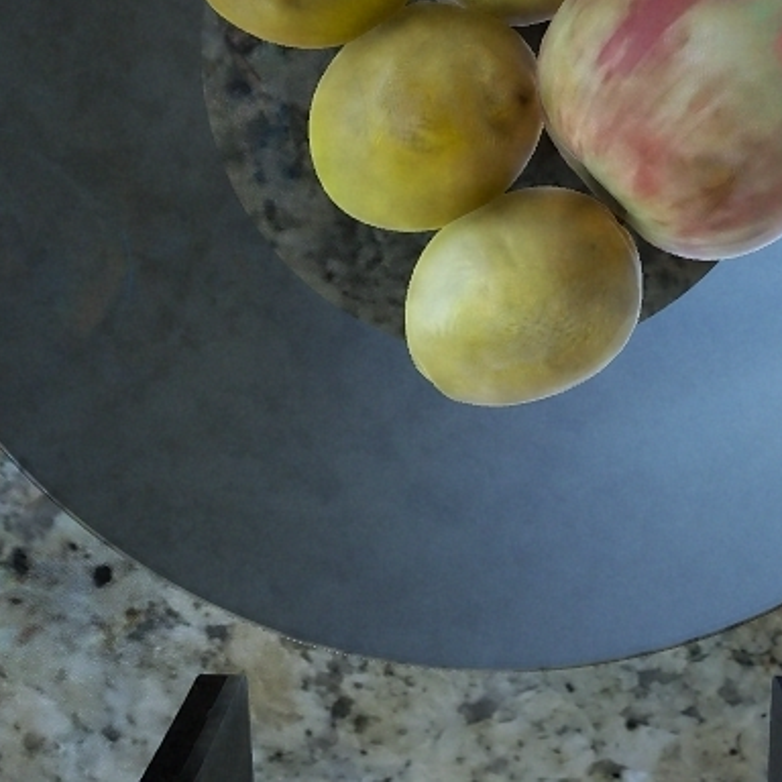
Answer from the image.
Getting the fingertips onto the point at [412, 212] requires moving 0.027 meters left, 0.068 meters up and 0.113 meters forward.
Expressed in the hand's own frame, the displacement to the point at [320, 131] is 0.052 meters left, 0.089 meters up and 0.116 meters forward.
